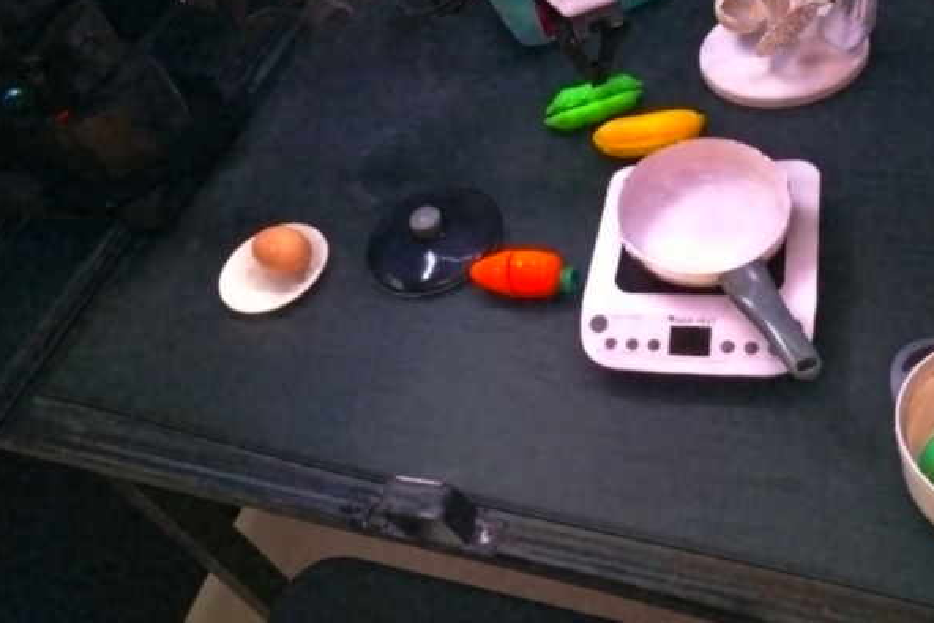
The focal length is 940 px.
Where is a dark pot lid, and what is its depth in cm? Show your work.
Pixel: (447, 243)
Opposite edges: (369, 273), (498, 209)
Size in the image = √((498 − 369)² + (273 − 209)²) = 144 px
Real size ≈ 12.0 cm
Depth = focal length × real size ÷ size in the image = 940 × 12.0 ÷ 144 = 78.3 cm
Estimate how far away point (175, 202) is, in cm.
90.6
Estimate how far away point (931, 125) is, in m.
0.722
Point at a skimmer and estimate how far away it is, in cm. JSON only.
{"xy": [795, 19], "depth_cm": 75.4}
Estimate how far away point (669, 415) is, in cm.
61.8
